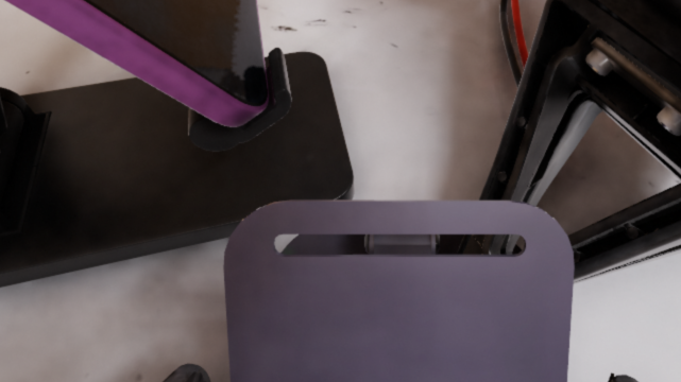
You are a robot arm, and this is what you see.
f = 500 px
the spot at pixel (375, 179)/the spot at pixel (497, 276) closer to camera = the spot at pixel (497, 276)
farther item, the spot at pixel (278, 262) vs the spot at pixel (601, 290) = the spot at pixel (601, 290)
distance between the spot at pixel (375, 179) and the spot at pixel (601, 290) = 7.6 centimetres
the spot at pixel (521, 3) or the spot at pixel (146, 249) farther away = the spot at pixel (521, 3)
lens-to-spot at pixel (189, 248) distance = 16.0 centimetres
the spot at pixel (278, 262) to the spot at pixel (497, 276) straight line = 3.6 centimetres
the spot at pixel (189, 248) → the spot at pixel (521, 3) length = 17.1 centimetres
